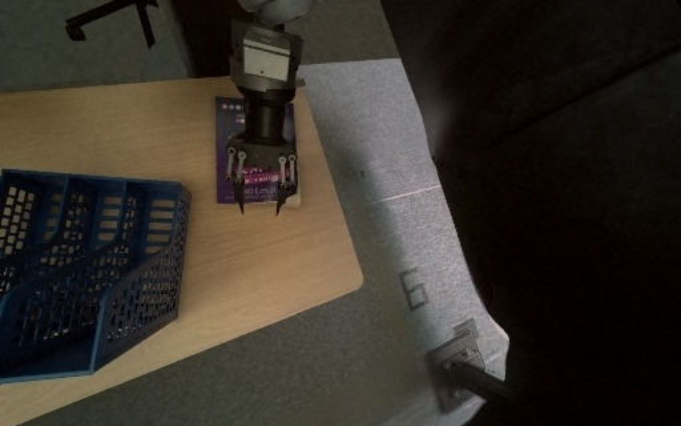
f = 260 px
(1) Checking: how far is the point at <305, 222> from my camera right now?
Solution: 625 millimeters
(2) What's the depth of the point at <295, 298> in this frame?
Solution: 587 millimeters
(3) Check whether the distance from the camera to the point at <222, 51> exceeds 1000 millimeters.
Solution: No
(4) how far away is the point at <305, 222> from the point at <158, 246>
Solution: 306 millimeters
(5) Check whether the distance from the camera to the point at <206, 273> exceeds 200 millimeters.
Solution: Yes
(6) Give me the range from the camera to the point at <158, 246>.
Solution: 529 millimeters
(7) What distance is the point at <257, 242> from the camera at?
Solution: 585 millimeters
